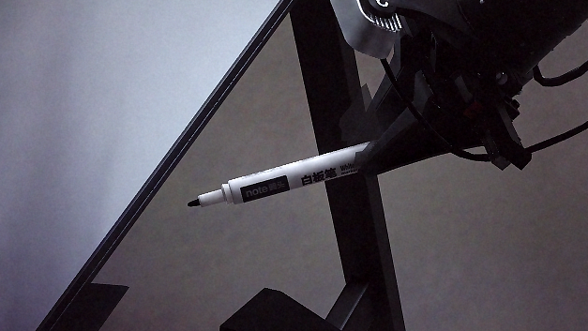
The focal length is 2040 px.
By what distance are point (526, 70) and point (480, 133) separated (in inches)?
2.10

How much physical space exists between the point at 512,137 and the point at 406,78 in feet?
0.33

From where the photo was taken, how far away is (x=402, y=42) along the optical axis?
118.0 centimetres

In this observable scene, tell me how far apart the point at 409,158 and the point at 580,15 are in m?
0.13

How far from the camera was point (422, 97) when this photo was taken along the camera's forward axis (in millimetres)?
1146

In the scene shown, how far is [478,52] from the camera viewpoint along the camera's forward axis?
1143 mm

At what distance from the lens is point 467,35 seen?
113.3cm

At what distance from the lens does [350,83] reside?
160.9 centimetres

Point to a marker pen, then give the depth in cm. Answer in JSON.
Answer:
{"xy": [321, 168], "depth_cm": 119.7}

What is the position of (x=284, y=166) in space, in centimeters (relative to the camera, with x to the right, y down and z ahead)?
(-0.6, 0.1, 120.0)

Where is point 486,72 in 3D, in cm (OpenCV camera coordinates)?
(10.8, -5.2, 114.9)

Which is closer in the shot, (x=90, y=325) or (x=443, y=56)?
(x=443, y=56)

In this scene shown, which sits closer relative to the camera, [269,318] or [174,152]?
[269,318]

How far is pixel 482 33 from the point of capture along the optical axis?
1.14 meters

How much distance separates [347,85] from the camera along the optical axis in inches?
63.24

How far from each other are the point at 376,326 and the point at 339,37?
33.8 cm

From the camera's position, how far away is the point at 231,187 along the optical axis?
1.20 m

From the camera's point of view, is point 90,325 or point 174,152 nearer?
point 90,325
